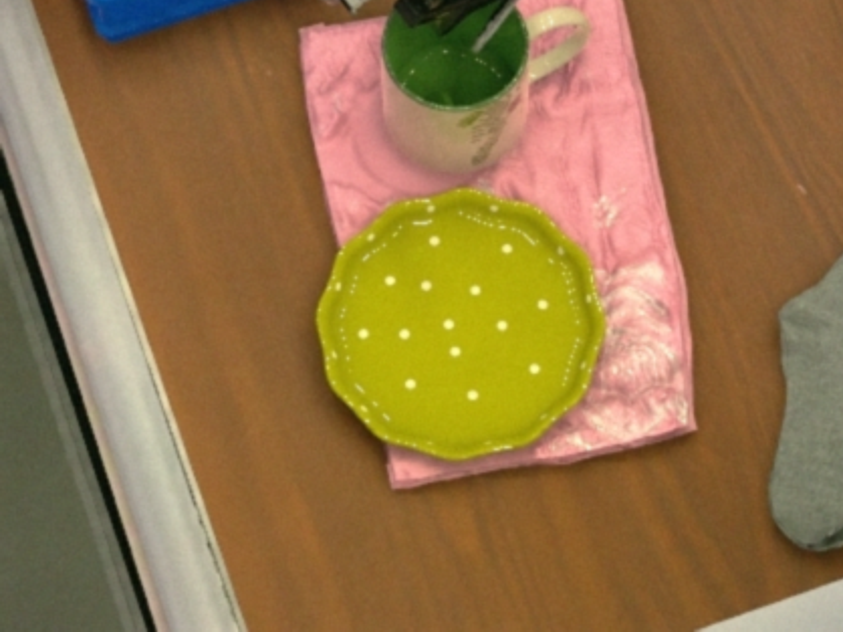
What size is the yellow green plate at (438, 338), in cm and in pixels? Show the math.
Physical size ≈ 19.6 cm
Edge pixels: (322, 355), (598, 292)
Size in the image = √((598 − 322)² + (355 − 292)²) = 283 px
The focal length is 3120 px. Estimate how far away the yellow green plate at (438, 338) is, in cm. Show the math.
Distance = focal length × physical size / size in the image = 3120 × 19.6 / 283 = 216.1 cm
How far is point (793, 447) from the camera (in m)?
2.148
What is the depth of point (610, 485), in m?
2.143
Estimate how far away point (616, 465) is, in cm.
214.9
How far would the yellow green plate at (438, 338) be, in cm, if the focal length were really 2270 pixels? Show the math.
Distance = focal length × physical size / size in the image = 2270 × 19.6 / 283 = 157.2 cm
